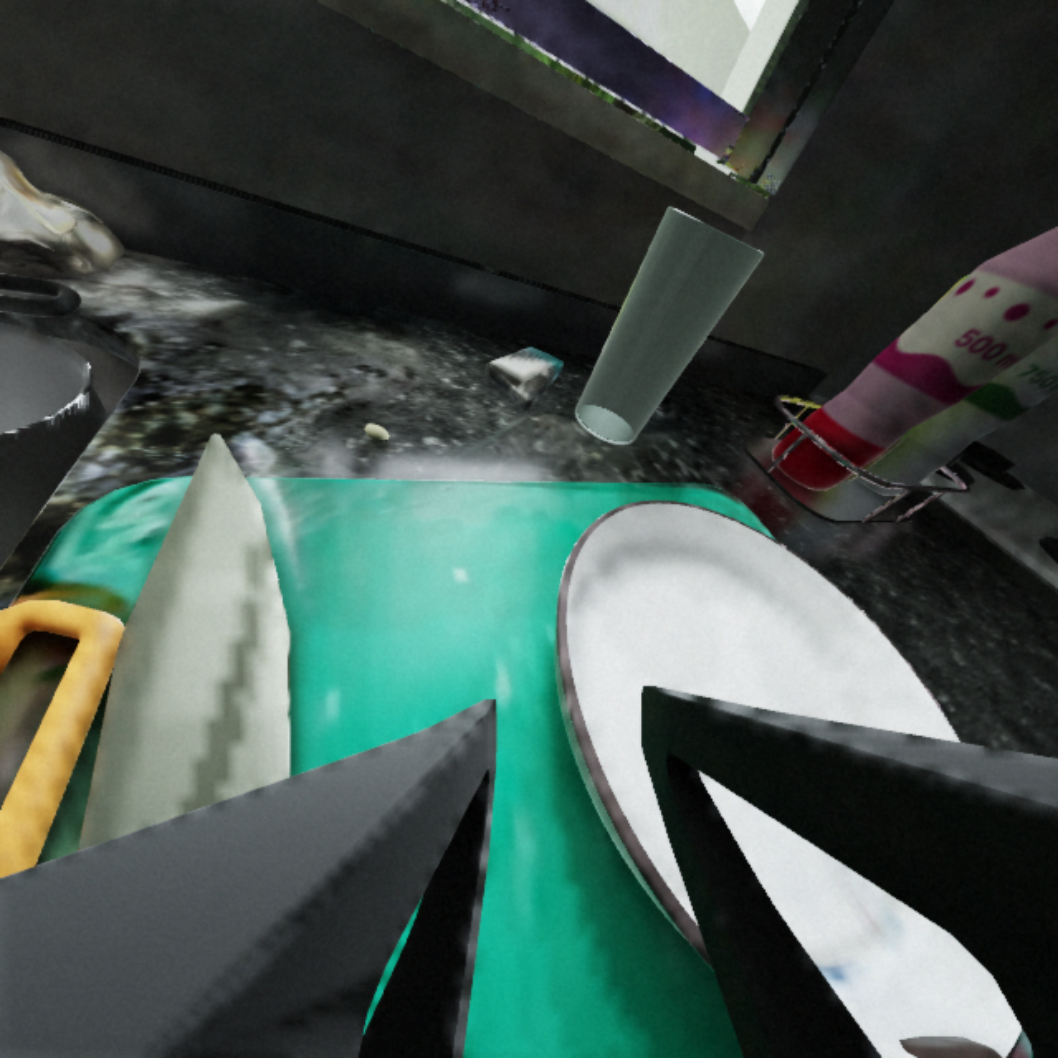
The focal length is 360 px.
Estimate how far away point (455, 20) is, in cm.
24.0
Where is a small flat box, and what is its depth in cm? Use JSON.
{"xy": [508, 371], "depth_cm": 30.3}
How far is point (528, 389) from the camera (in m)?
0.294
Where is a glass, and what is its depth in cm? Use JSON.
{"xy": [701, 262], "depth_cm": 21.1}
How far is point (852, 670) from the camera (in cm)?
19.1
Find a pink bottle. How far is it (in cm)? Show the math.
Pixel: (961, 361)
Endpoints: (923, 316), (975, 391)
Size in pixels = √((975 - 923)² + (391 - 316)²) = 91 px
True size ≈ 7.0 cm
Depth = focal length × true size / size in pixels = 360 × 7.0 / 91 = 27.7 cm
